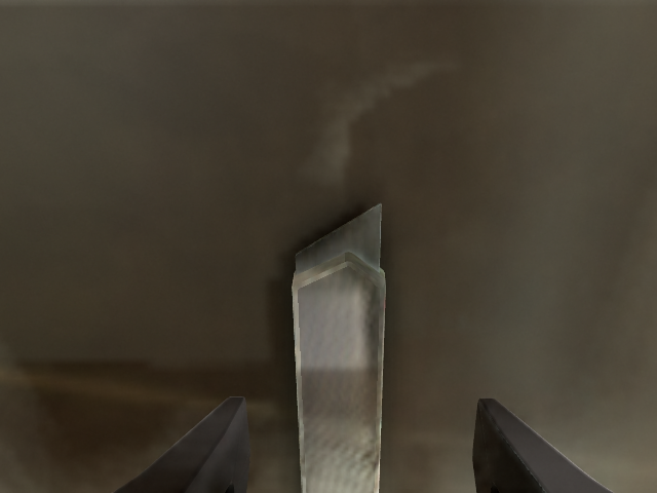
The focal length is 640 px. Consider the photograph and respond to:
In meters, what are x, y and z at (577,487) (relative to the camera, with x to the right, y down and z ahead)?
(0.030, 0.029, 0.076)

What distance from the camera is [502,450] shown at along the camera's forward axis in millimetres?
93

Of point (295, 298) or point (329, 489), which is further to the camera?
point (329, 489)

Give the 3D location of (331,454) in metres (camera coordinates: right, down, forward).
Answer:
(0.001, 0.047, 0.145)

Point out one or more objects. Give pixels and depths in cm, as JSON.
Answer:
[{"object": "silver utility knife", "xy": [335, 315], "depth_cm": 12.7}]

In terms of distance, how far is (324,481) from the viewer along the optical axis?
5.88 inches

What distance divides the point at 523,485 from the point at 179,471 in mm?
44

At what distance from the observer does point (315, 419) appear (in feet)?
0.461

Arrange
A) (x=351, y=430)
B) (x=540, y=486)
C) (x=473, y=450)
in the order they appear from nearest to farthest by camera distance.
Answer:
(x=540, y=486) < (x=473, y=450) < (x=351, y=430)

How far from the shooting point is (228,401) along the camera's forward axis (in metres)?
0.109

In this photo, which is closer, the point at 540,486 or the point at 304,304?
the point at 540,486

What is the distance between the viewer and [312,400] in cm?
13.8

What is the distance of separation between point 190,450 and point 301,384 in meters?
0.050

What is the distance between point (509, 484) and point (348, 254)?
51mm

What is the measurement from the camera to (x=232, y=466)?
10.1cm

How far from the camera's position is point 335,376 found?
0.442 ft

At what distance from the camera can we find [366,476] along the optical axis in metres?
0.148

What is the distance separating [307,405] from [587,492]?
7.3 cm
